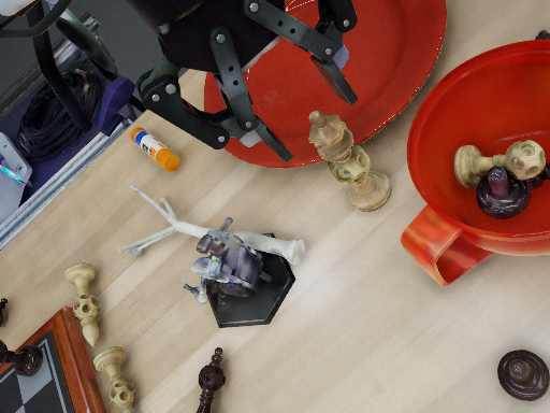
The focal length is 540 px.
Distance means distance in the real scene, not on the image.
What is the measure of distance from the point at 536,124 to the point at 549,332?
0.15 meters

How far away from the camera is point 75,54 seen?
0.98 m

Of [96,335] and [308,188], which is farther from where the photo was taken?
[96,335]

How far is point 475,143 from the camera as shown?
0.42 metres

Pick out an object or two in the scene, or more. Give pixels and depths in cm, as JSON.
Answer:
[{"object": "dark brown pawn", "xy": [522, 364], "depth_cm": 31.9}, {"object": "white branching stick", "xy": [188, 230], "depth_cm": 51.2}]

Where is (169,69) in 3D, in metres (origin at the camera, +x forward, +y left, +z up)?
(0.310, 0.060, 0.078)

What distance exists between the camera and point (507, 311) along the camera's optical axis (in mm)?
369

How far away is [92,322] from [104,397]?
73mm

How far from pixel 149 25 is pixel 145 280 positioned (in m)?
0.31

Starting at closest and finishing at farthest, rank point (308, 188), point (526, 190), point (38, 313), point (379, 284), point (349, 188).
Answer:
point (526, 190) → point (379, 284) → point (349, 188) → point (308, 188) → point (38, 313)

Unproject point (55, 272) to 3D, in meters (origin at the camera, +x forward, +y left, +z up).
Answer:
(0.617, 0.250, -0.075)

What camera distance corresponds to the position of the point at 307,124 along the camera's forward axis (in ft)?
1.71

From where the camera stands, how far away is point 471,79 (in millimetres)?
383

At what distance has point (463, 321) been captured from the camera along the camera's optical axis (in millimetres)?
381

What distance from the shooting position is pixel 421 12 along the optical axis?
1.595 feet

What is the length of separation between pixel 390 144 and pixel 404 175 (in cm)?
3.5

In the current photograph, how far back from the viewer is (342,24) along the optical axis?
12.77 inches

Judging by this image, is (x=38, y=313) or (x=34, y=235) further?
(x=34, y=235)
